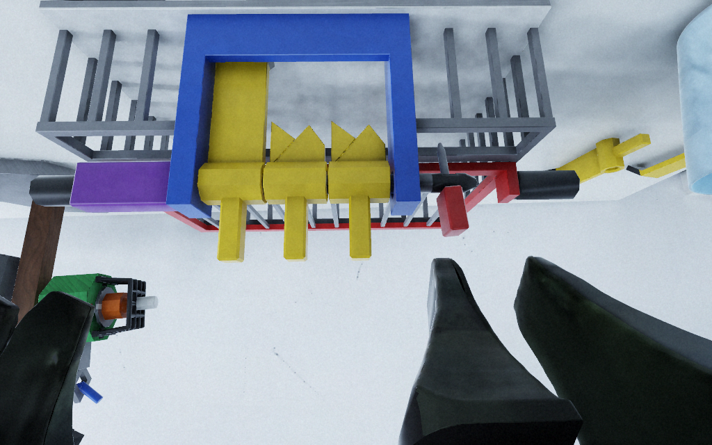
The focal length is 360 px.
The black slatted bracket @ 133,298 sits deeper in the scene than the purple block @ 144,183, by 22.0 cm.
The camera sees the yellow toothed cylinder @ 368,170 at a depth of 15.1 cm.
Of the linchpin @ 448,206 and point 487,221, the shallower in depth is the linchpin @ 448,206.
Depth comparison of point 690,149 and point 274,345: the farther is point 274,345.
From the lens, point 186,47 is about 16.2 cm away.
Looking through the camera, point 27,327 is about 15.6 cm away.
